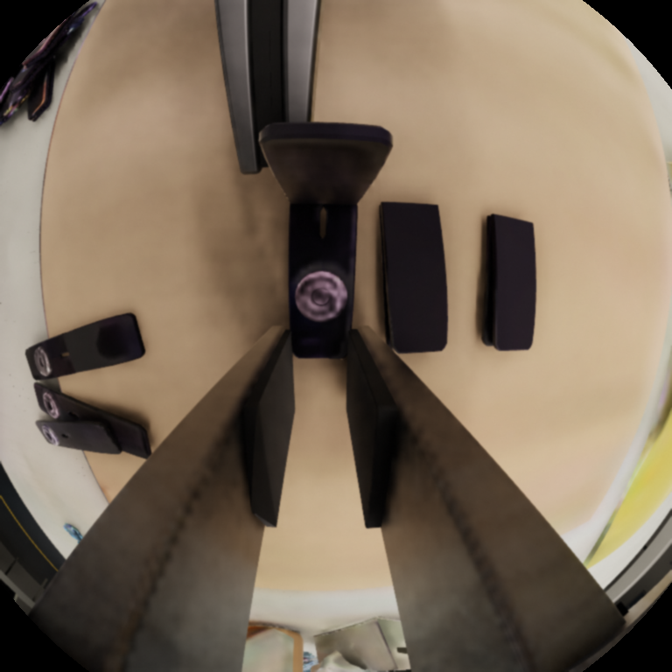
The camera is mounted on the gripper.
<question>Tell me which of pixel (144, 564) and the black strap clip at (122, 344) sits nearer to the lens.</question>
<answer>pixel (144, 564)</answer>
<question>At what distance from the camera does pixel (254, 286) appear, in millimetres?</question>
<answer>about 91 millimetres</answer>
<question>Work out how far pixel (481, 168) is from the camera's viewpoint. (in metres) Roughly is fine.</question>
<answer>about 0.08 metres</answer>
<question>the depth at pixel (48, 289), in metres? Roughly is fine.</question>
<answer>about 0.08 metres</answer>
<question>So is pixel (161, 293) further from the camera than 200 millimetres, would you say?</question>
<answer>no</answer>
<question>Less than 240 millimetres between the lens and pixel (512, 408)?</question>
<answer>yes</answer>
